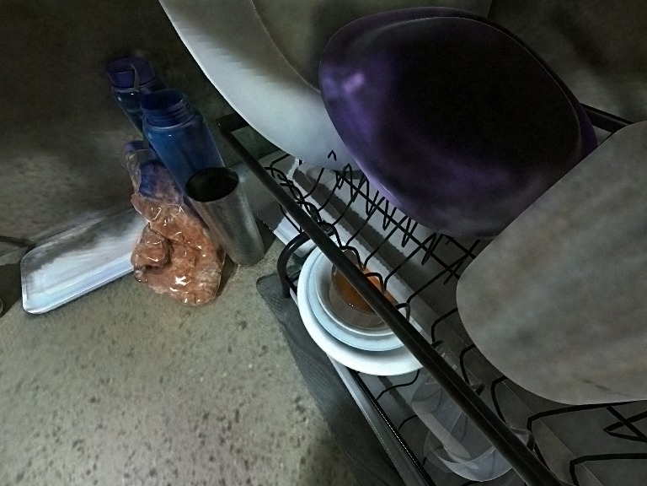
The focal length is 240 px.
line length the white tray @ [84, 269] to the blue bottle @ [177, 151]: 34 cm
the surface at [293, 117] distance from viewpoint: 17 cm
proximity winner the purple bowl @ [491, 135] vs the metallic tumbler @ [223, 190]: the purple bowl
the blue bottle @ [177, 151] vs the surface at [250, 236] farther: the surface at [250, 236]
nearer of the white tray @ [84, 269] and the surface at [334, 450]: the surface at [334, 450]
